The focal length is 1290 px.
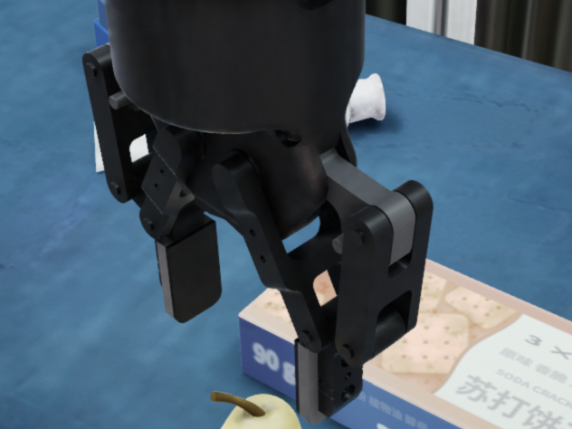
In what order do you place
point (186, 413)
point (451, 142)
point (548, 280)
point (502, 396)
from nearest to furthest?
point (502, 396) < point (186, 413) < point (548, 280) < point (451, 142)

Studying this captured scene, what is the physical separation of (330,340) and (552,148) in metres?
0.42

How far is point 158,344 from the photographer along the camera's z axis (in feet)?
2.17

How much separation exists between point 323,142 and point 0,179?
44.4 cm

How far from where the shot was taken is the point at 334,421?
2.020 ft

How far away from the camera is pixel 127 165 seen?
1.480 ft

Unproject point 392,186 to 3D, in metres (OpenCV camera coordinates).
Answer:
(0.063, -0.016, 0.762)

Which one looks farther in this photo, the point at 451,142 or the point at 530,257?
the point at 451,142

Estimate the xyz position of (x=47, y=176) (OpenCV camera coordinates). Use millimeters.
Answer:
(-143, -22, 778)

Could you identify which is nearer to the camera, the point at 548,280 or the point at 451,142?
the point at 548,280

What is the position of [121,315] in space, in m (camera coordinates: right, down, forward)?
(-0.086, 0.053, 0.679)

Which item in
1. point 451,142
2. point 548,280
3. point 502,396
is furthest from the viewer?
point 451,142

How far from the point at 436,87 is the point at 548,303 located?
217 millimetres

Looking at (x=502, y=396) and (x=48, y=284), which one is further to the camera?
(x=48, y=284)

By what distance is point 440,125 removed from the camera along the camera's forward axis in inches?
31.95

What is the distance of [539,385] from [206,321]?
184mm

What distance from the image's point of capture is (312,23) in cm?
34.5

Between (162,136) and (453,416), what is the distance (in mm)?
226

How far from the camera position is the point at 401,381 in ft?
1.91

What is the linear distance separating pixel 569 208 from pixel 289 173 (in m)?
0.40

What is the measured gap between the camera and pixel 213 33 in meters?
0.34

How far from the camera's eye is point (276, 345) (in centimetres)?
61.2

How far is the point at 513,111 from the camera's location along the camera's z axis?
822mm
